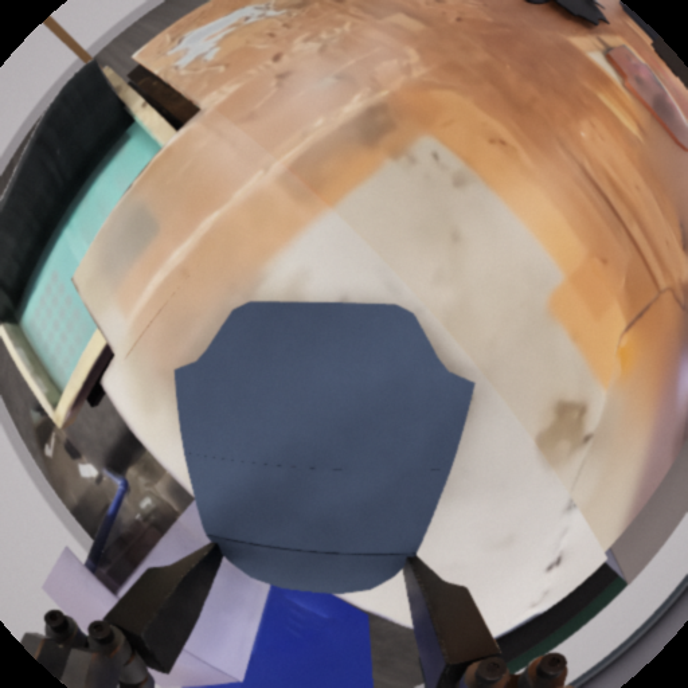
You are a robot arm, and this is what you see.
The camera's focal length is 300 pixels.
1. Of the surface at (543, 562) and the surface at (261, 518), which one is farther from the camera?
(A) the surface at (543, 562)
(B) the surface at (261, 518)
A
2. is the surface at (296, 394) further away than 2 inches from cam
(A) No
(B) Yes
B
3. Does the camera see the surface at (464, 269) from a shorter distance than the surface at (124, 135)?
(A) Yes
(B) No
A
4. What is the depth value of the surface at (231, 433)?
(A) 1 inch
(B) 2 inches
(C) 4 inches
C
5. Looking at this photo, what's the depth of the surface at (556, 178)?
(A) 4 inches
(B) 9 inches
A
